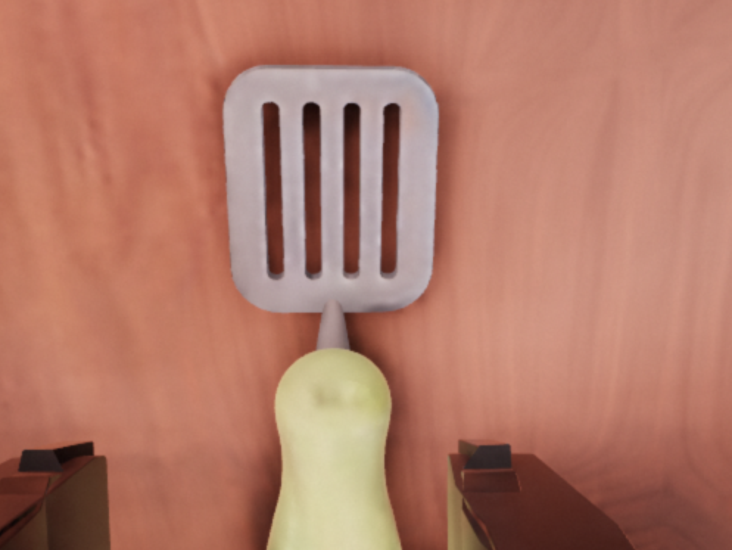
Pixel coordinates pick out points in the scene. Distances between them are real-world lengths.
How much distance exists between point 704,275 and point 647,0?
47 millimetres

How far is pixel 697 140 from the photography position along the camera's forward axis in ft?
0.50

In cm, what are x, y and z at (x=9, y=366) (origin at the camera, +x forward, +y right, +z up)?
(15.8, -5.9, -1.5)

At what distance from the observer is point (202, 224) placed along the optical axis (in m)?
0.15

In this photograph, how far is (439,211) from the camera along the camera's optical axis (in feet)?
0.51

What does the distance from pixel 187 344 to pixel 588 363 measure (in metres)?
0.07

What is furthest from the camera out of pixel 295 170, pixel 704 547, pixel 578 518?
pixel 704 547

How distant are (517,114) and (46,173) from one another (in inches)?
2.99

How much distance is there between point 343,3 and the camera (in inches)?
5.71

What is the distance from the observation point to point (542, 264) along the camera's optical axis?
0.16 m

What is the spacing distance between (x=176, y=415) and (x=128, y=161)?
4.4cm

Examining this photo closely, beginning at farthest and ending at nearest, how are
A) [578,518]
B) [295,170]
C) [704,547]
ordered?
[704,547], [295,170], [578,518]

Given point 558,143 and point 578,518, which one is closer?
point 578,518

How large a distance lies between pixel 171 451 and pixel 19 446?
0.03 meters

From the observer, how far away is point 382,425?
0.15 metres

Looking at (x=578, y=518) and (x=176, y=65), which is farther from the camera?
(x=176, y=65)

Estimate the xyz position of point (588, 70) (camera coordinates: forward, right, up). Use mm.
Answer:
(149, 36, 33)

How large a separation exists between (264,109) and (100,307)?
4.3 cm

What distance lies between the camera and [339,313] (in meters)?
0.15

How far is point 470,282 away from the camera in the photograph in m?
0.16

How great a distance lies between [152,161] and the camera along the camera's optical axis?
150mm

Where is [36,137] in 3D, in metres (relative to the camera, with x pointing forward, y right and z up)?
(0.149, -0.052, 0.022)
